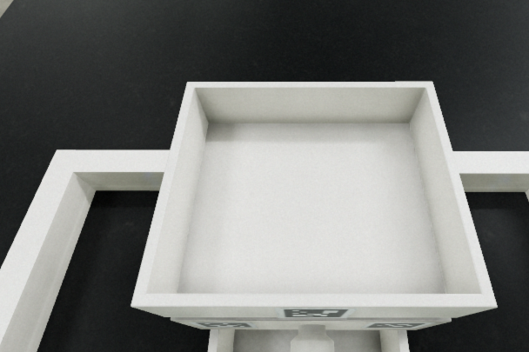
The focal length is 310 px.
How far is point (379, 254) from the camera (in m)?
0.125
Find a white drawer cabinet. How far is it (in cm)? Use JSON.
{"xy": [318, 189], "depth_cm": 13.9}
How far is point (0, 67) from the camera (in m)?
0.320
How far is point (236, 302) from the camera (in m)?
0.093
